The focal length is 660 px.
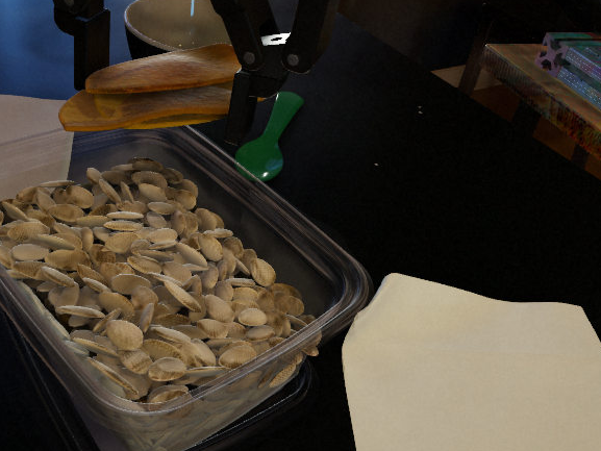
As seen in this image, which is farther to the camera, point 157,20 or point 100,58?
point 157,20

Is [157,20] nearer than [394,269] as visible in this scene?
No

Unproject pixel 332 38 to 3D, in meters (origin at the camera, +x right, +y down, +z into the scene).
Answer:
(0.034, -0.199, 0.699)

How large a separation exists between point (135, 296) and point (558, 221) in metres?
0.338

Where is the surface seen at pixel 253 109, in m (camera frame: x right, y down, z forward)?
(-0.022, -0.054, 0.308)

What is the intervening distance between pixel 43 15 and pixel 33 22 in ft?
0.064

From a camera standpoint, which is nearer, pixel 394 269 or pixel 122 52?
pixel 394 269

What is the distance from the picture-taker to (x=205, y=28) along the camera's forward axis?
55.7cm

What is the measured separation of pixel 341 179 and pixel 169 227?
17.8 centimetres

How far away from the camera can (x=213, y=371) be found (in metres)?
0.262

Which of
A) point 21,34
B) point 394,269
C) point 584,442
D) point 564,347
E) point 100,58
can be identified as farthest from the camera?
point 21,34

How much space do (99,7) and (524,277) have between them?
0.307m

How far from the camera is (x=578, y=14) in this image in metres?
0.785

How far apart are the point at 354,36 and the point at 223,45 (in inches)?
15.38

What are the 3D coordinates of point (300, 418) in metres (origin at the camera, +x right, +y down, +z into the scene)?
(0.000, 0.093, 0.319)

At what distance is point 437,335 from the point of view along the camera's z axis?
1.236 feet

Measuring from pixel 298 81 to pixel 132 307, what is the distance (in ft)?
1.202

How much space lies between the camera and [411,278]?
1.248 ft

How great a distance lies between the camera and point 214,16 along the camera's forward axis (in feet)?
1.814

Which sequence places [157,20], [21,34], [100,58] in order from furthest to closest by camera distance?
[21,34] → [157,20] → [100,58]

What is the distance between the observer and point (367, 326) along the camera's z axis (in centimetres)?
36.1

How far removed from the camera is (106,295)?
286 millimetres

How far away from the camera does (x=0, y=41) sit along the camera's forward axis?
559 millimetres
